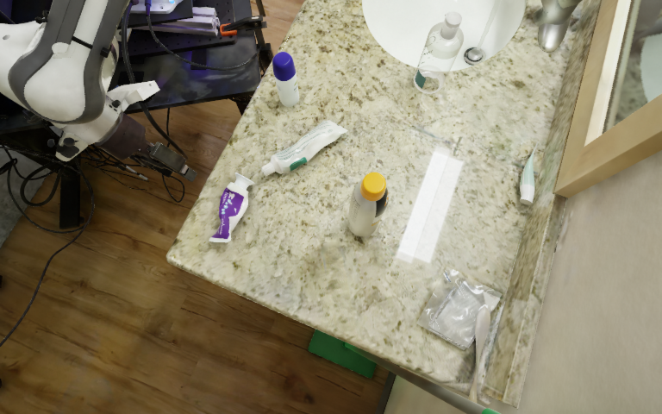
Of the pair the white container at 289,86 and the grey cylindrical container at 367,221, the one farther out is the white container.
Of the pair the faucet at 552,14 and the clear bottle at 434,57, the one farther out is the faucet.
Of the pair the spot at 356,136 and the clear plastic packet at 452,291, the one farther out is the spot at 356,136.
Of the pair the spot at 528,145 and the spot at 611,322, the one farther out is the spot at 528,145.
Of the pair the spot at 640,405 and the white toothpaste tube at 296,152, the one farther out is the white toothpaste tube at 296,152.
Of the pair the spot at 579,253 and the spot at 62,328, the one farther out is the spot at 62,328.
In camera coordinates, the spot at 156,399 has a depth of 130.6cm.
